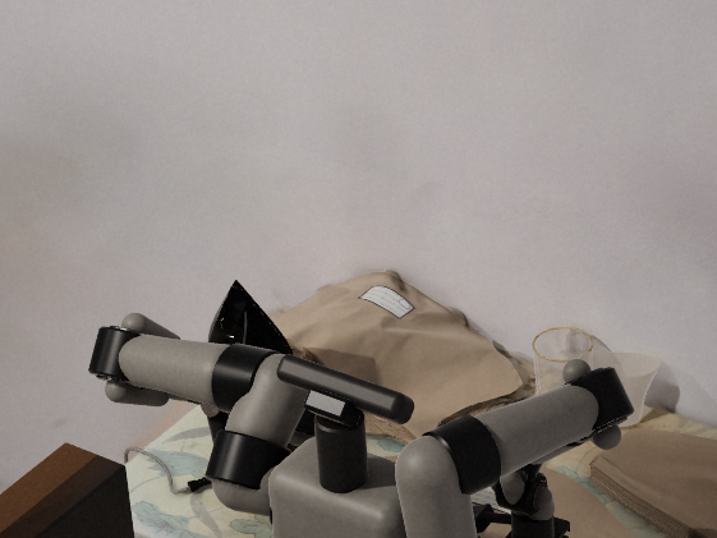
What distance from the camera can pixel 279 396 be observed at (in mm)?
3699

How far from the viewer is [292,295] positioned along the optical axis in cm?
483.8

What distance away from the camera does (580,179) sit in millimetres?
4342

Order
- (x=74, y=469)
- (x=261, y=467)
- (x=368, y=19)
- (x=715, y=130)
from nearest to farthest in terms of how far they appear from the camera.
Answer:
(x=74, y=469) → (x=261, y=467) → (x=715, y=130) → (x=368, y=19)

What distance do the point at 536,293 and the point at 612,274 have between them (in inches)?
6.17

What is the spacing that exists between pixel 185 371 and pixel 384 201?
0.900 m

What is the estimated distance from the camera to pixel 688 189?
4.230 m

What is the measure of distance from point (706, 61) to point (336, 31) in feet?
2.100

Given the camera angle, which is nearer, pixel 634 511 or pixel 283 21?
pixel 634 511

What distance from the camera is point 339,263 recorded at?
4734 millimetres

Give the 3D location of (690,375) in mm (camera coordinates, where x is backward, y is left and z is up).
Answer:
(-4404, -485, -155)

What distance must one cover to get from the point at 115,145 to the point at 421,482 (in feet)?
5.147

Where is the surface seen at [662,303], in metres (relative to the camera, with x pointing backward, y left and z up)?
(-4.367, -0.440, -0.050)

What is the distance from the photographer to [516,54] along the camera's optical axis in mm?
4296

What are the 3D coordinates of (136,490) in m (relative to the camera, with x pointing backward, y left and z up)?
(-4.378, 0.322, -0.320)

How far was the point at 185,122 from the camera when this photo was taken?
4.783m

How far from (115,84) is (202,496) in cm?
80.5

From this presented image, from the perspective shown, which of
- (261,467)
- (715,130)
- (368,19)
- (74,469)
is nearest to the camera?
(74,469)

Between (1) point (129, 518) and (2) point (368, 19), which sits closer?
(1) point (129, 518)

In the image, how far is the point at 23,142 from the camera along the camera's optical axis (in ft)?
16.560

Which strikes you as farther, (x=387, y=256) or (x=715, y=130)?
(x=387, y=256)

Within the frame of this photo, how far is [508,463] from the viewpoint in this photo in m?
3.533

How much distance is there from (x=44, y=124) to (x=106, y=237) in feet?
0.708
